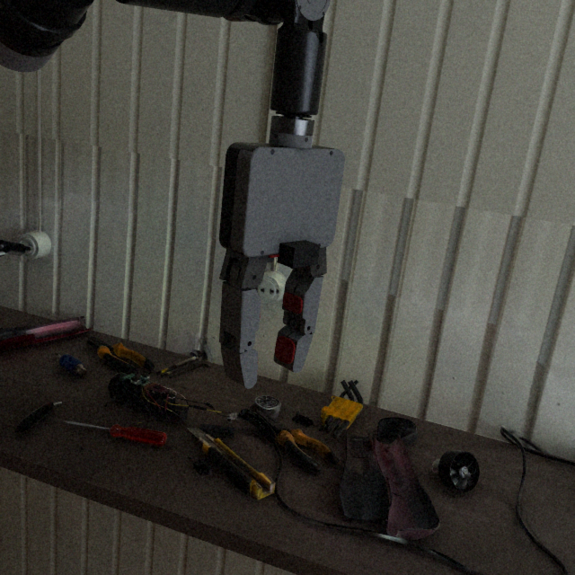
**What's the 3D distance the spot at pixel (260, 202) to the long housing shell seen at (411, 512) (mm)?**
450 mm or so.

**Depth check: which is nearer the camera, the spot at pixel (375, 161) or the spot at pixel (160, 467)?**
The spot at pixel (160, 467).

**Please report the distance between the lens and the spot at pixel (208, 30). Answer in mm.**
It's about 1025 mm away.

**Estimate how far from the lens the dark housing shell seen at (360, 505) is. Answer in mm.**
Approximately 808 mm.

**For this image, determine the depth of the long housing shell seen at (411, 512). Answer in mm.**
About 806 mm from the camera.

